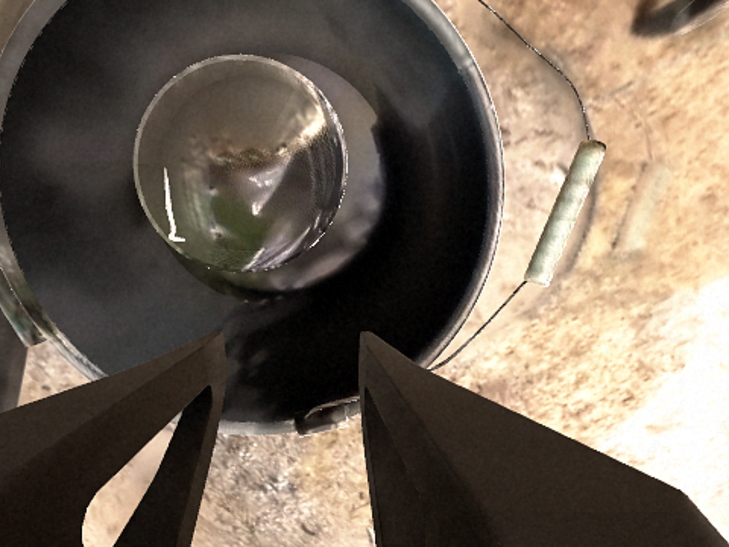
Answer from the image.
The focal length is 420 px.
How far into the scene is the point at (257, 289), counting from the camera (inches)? It's 15.9 inches away.
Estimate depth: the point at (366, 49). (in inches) That's 11.1 inches.
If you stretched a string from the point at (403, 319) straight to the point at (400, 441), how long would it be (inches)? roughly 9.9 inches
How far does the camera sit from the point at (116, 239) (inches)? Roughly 12.3 inches.
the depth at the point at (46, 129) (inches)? Roughly 9.1 inches.
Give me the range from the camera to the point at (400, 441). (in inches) I'd say 2.4 inches.
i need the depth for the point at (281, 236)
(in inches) The camera is 15.2 inches from the point at (281, 236).
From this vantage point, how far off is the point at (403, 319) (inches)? 12.3 inches from the camera.
